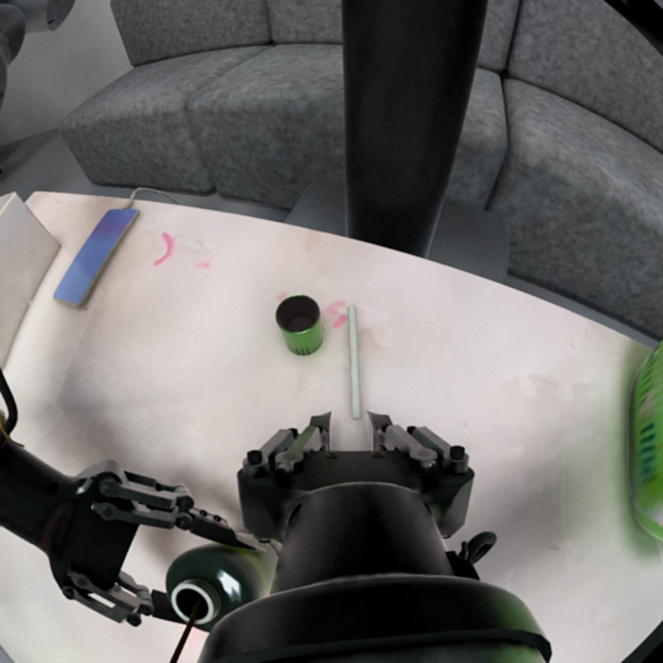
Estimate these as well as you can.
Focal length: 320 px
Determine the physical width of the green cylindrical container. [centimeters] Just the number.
3.4

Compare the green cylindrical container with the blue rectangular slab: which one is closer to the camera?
green cylindrical container

